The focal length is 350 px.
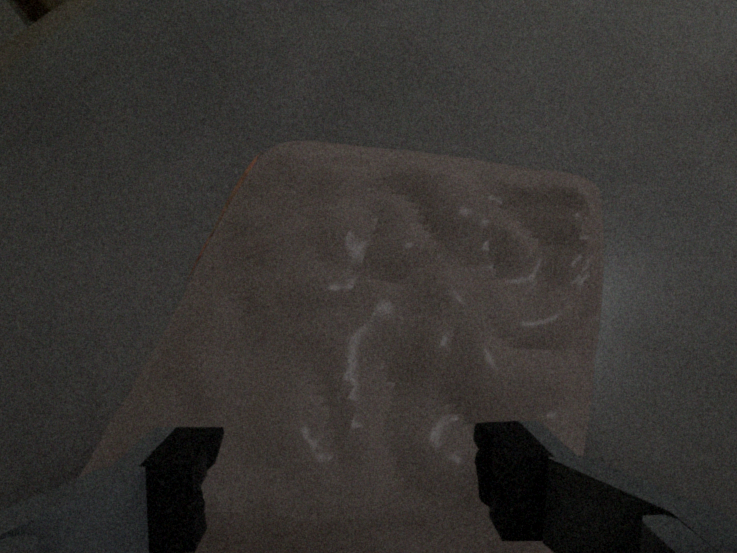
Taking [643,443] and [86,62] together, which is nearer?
[643,443]

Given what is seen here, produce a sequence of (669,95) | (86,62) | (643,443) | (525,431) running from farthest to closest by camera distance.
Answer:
1. (669,95)
2. (86,62)
3. (643,443)
4. (525,431)

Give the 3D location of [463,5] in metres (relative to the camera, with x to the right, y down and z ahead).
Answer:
(0.048, -0.136, 0.178)

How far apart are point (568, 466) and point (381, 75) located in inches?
6.02

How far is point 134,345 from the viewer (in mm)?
99

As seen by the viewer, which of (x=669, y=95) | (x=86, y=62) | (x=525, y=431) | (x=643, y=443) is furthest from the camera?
(x=669, y=95)

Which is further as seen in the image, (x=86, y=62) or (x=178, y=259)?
(x=86, y=62)

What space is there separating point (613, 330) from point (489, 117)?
0.316ft

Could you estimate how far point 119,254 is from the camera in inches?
4.29

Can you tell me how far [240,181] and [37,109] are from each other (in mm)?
78

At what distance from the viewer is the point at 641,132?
0.156 m

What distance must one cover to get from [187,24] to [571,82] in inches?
6.81

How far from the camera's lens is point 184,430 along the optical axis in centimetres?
7.7

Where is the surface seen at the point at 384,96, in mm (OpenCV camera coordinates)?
(7, -75, 148)

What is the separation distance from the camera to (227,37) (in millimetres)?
151

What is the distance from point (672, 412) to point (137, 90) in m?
0.216

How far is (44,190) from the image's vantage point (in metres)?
0.115

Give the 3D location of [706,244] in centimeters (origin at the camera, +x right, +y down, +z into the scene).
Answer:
(13.0, -1.2, 13.6)

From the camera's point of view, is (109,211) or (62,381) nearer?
(62,381)

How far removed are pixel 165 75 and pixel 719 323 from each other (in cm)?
22.4

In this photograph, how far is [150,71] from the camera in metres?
0.139

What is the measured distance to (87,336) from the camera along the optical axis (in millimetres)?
99

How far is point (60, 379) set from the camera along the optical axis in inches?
3.70
